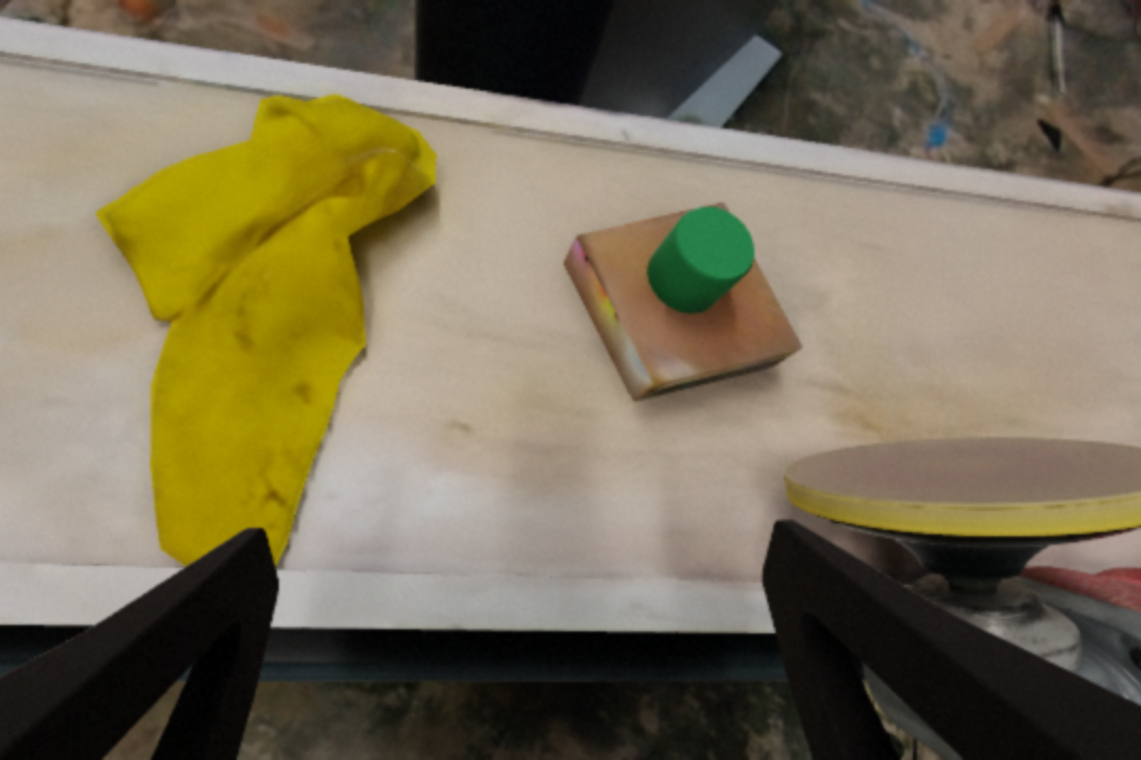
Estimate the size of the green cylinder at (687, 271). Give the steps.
True size ≈ 3.7 cm
Opposite edges: (660, 299), (739, 220)
Size in the image = √((739 − 660)² + (299 − 220)²) = 112 px
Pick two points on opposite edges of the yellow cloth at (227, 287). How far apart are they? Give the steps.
True size ≈ 14.3 cm
Opposite edges: (150, 476), (305, 101)
Size in the image = √((305 − 150)² + (476 − 101)²) = 406 px
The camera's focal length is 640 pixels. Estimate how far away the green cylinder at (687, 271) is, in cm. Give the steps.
Distance from the camera = focal length × true size ÷ size in the image = 640 × 3.7 ÷ 112 = 21.1 cm
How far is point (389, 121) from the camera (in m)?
0.239
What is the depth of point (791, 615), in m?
0.101
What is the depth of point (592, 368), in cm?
23.6
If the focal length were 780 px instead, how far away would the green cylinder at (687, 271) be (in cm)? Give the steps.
Distance from the camera = focal length × true size ÷ size in the image = 780 × 3.7 ÷ 112 = 25.8 cm
